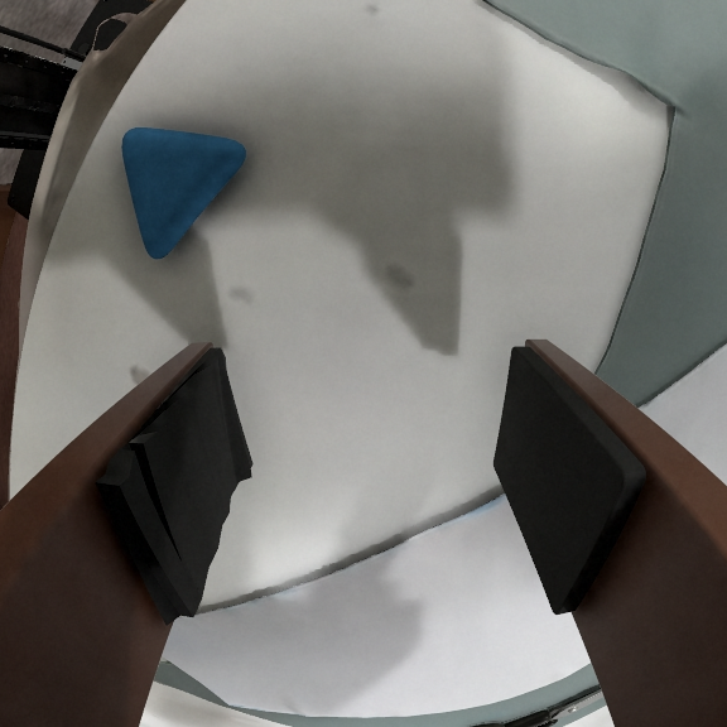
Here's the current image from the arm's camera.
The distance separating the surface at x=424, y=715 from the fingertips is 259 millimeters.
In the plane normal to the approach direction, the tool must move to align with the surface at x=709, y=331 by 104 millimeters to the right and 9 millimeters up.
Measured at the fingertips, my distance to the surface at x=699, y=101 is 121 millimeters.
The remaining forward travel before the fingers are even with the surface at x=709, y=331 is 24 millimeters.
